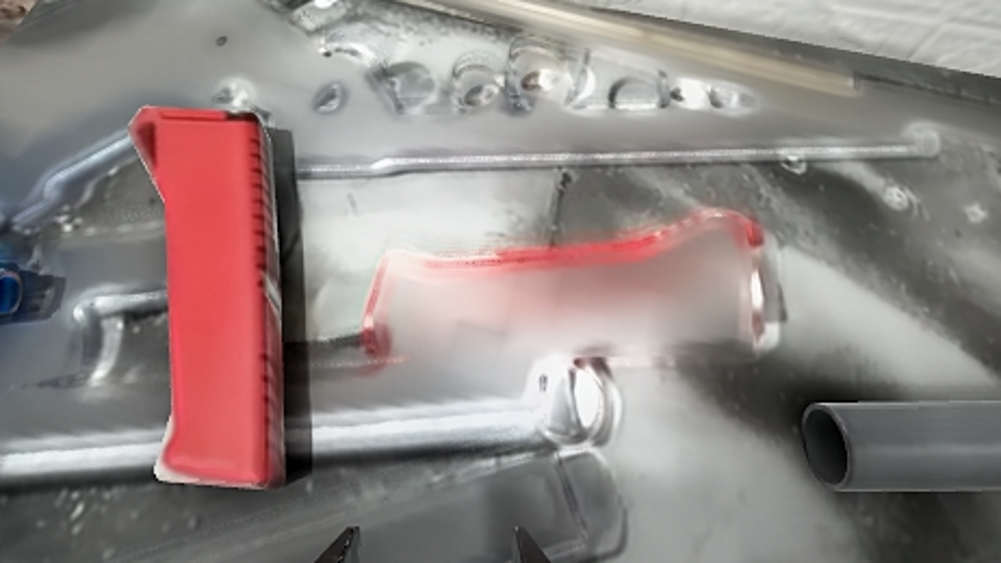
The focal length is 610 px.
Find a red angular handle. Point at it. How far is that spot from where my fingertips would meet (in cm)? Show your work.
Where the fingertips would meet: pixel (436, 539), depth ≈ 11.2 cm
Red angular handle: pixel (206, 341), depth ≈ 16.5 cm
Forward = object depth - fingertip depth = 16.5 - 11.2 = 5.3 cm
Right of the fingertips ≈ -6.4 cm
Down from the fingertips ≈ -2.4 cm
Total distance = sqrt(forward^2 + right^2 + down^2) = sqrt(5.3^2 + (-6.4)^2 + (-2.4)^2) = 8.6 cm
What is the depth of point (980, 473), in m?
0.15
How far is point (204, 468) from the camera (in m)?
0.15
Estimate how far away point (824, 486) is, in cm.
16.3
